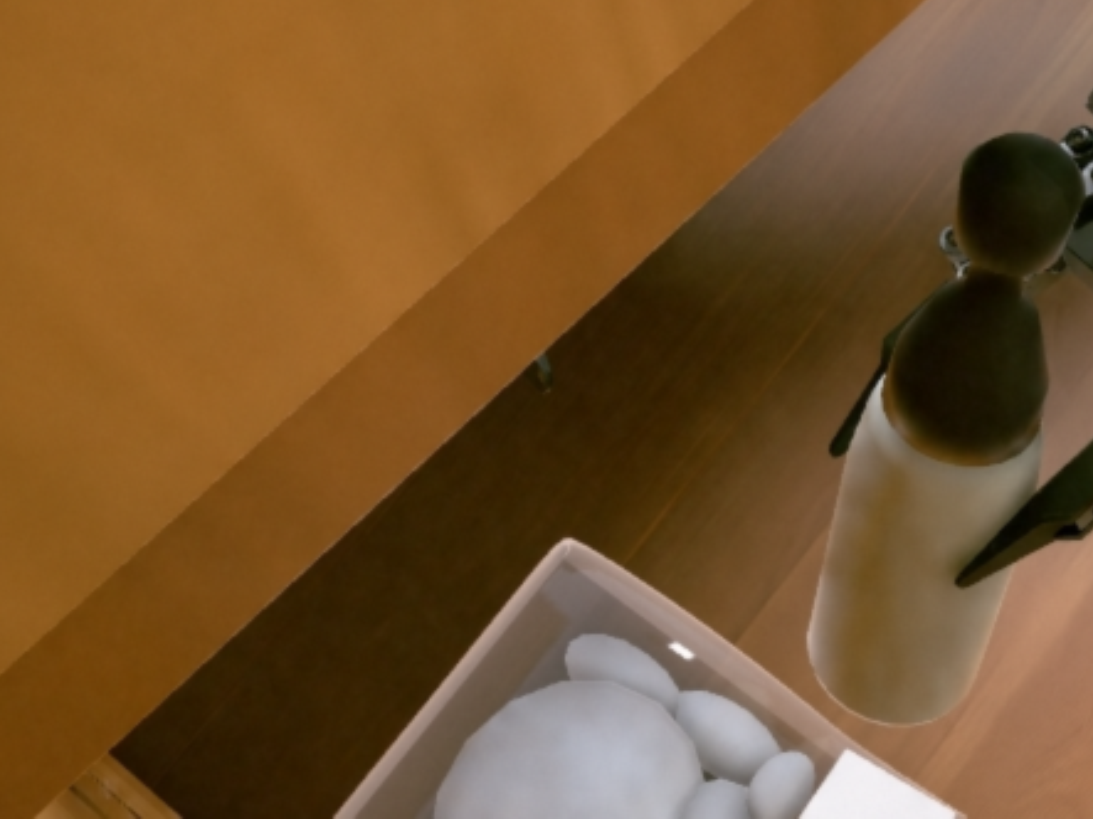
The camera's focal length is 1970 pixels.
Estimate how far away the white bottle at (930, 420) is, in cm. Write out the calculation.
Actual size ≈ 5.0 cm
Edges: (866, 403), (1043, 452)
Size in the image = √((1043 − 866)² + (452 − 403)²) = 184 px
Depth = focal length × actual size ÷ size in the image = 1970 × 5.0 ÷ 184 = 53.5 cm
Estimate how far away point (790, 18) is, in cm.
42.0
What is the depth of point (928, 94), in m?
1.060
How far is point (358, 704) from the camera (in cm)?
96.6
